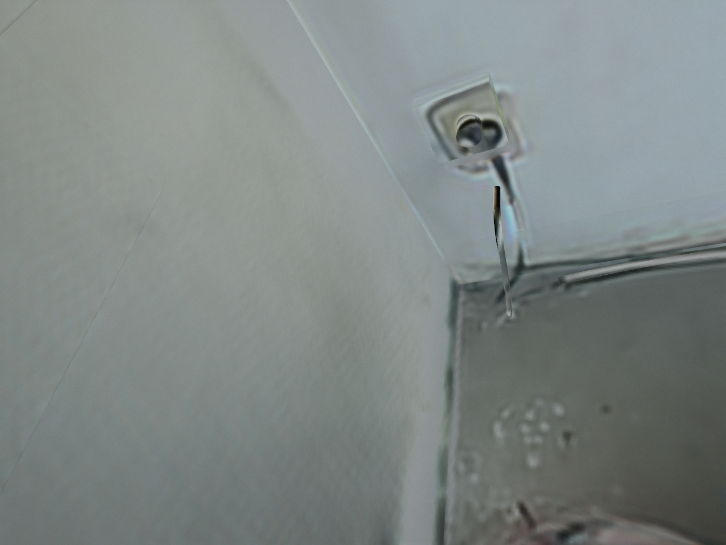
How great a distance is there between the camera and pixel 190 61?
317 mm

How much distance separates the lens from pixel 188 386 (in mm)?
277

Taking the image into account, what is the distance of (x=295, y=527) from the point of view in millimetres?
339

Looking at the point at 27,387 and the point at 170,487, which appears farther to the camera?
the point at 170,487

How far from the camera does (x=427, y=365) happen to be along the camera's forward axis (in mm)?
603

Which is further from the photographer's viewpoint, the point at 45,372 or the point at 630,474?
the point at 630,474

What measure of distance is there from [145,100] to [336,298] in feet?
0.737

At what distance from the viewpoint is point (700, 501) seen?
0.474 m

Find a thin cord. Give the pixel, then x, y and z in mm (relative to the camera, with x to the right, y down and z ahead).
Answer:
(507, 291), at (191, 25, 623)

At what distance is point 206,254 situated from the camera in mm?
304

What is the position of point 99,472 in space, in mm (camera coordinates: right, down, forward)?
(-126, 95, 225)

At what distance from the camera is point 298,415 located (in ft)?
1.184

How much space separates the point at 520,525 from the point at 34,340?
1.730 feet

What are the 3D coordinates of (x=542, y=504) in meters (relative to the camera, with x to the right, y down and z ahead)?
(0.205, 0.264, 0.537)

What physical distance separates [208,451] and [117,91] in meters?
0.214

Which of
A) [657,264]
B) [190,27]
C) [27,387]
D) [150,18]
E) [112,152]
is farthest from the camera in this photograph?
[657,264]

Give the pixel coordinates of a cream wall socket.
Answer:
[482, 103]

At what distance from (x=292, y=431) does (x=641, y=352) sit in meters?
0.454

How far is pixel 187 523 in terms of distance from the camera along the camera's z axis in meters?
0.263
